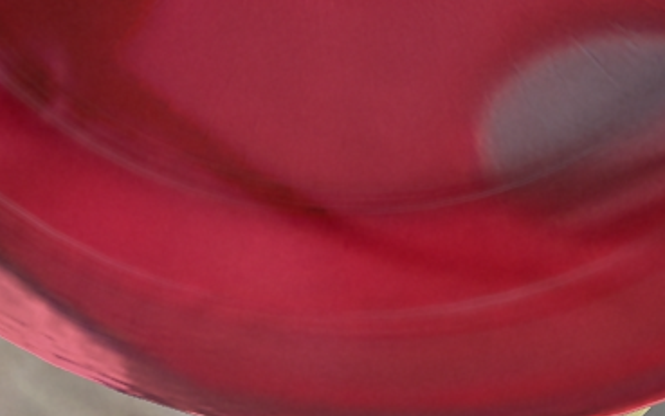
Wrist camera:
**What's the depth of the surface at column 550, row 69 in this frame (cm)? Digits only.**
10.7

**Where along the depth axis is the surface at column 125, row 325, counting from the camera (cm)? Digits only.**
10.6

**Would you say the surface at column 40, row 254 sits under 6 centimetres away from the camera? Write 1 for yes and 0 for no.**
0

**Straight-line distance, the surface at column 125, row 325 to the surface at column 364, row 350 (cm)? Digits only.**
1.7

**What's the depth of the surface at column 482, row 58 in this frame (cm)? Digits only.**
10.7

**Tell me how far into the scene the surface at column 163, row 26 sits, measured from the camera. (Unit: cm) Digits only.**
10.9

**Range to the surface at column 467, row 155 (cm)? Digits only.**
11.1

